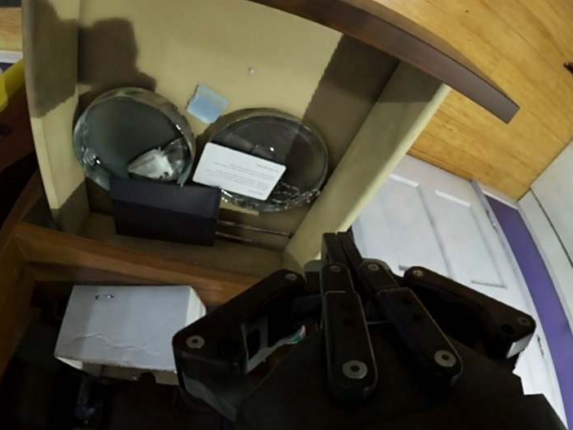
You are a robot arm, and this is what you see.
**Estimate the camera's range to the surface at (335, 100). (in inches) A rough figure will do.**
11 inches

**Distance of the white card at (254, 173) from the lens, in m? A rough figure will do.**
0.33 metres

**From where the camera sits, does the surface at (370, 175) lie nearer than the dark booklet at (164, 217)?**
Yes

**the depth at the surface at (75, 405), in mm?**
349 millimetres

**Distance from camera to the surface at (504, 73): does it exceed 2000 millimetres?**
No

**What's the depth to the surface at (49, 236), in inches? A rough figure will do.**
9 inches

